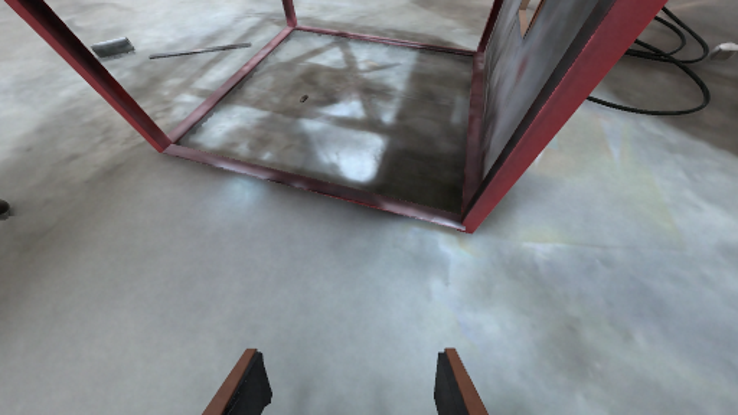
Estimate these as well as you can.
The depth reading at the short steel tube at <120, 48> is 0.64 meters.
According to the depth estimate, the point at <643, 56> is 0.64 meters from the camera.
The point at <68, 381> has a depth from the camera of 0.27 meters.
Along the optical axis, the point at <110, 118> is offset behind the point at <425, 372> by 0.24 meters.
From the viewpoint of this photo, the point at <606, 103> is 0.53 meters away.
